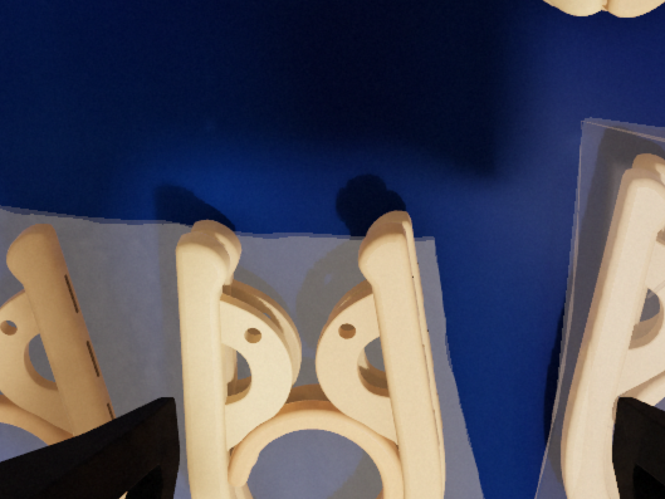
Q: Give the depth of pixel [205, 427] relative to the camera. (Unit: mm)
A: 252 mm.
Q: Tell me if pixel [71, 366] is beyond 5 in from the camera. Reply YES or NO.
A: YES.
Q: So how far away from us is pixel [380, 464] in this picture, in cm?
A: 25.6 cm.
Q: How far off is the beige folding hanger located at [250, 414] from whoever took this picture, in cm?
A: 25.3 cm.
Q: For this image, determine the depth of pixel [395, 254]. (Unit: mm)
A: 229 mm.
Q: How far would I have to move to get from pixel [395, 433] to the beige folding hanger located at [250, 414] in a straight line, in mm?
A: 38 mm.
